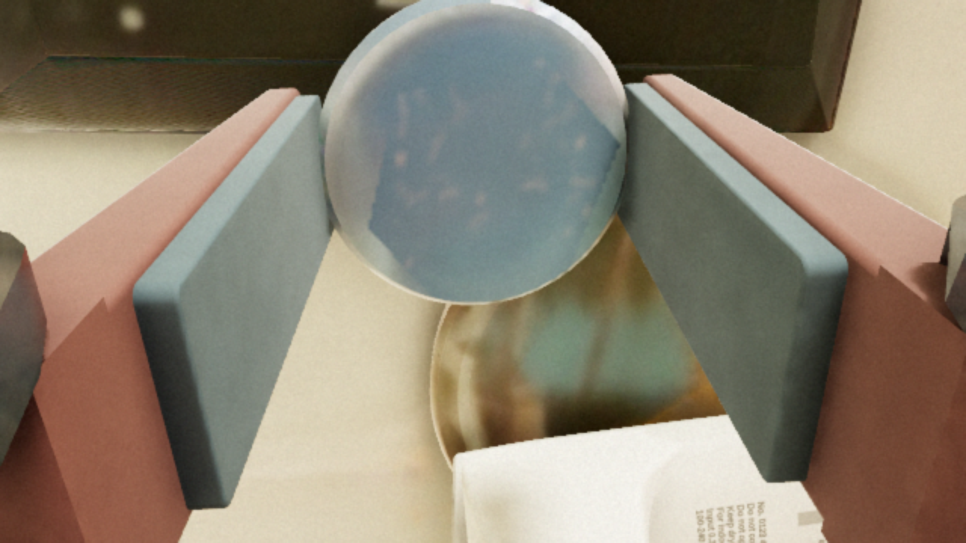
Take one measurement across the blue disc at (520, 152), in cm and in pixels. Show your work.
Physical size ≈ 4.1 cm
Endpoints: (319, 152), (629, 152)
Size in pixels = 629 - 319 = 310 px
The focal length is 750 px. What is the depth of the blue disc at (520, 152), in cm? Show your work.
Distance from the camera = focal length · physical size / size in pixels = 750 · 4.1 / 310 = 9.9 cm
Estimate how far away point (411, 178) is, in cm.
10.1
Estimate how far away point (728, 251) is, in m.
0.064
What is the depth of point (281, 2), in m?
0.119
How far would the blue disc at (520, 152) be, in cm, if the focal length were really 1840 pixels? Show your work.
Distance from the camera = focal length · physical size / size in pixels = 1840 · 4.1 / 310 = 24.3 cm
